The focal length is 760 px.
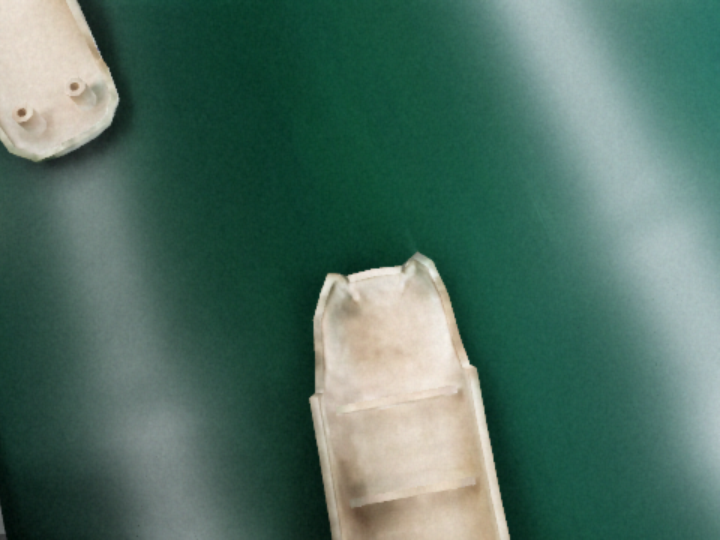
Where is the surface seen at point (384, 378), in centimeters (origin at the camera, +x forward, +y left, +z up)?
(14.7, -0.5, -2.1)

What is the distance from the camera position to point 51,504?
0.485ft

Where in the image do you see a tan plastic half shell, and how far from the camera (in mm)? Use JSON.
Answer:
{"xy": [428, 389], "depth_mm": 146}

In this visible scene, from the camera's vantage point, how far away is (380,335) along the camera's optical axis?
150 millimetres

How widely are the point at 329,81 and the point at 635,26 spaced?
7.1 centimetres

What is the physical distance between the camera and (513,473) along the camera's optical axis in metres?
0.142

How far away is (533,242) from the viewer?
6.12 inches

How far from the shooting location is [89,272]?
6.37 inches

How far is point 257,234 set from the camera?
161mm

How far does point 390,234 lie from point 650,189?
0.056 metres

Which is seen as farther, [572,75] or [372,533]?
[572,75]

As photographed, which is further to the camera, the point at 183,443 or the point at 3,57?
the point at 3,57

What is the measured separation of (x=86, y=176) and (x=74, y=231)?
1.3cm

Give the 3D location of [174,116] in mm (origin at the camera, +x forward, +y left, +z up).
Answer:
(171, 41, 34)

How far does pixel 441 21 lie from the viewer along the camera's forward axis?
0.173 metres

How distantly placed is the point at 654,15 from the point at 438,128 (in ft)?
0.187

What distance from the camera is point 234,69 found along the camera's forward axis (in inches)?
6.84
